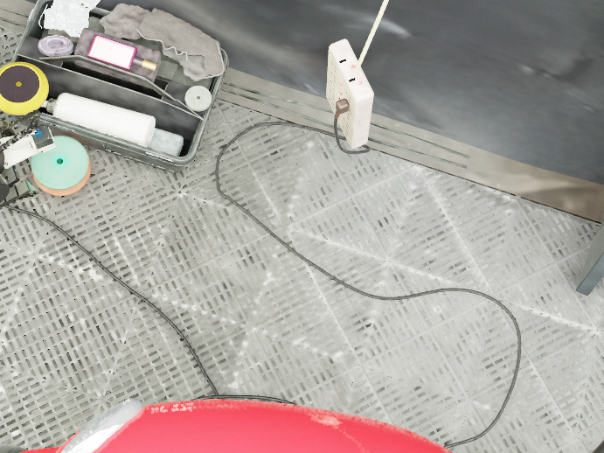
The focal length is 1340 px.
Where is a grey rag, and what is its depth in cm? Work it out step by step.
Pixel: (177, 42)
Opposite edges: (112, 10), (225, 70)
Size in the image = sqrt((225 - 112)^2 + (70 - 10)^2) = 128 px
Actual size: about 23.4 cm
Distance = focal length * actual size / size in the image = 1340 * 23.4 / 128 = 245.0 cm
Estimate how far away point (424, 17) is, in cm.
215.9
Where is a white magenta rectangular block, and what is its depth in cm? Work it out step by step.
Pixel: (122, 56)
Opposite edges: (90, 45), (156, 67)
Size in the image = sqrt((156 - 90)^2 + (67 - 45)^2) = 70 px
Actual size: about 12.2 cm
Distance = focal length * actual size / size in the image = 1340 * 12.2 / 70 = 233.5 cm
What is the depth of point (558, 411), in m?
2.324
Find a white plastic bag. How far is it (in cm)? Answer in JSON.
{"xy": [60, 19], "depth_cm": 240.4}
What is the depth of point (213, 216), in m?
2.407
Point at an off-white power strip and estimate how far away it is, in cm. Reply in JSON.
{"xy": [348, 106], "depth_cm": 216.4}
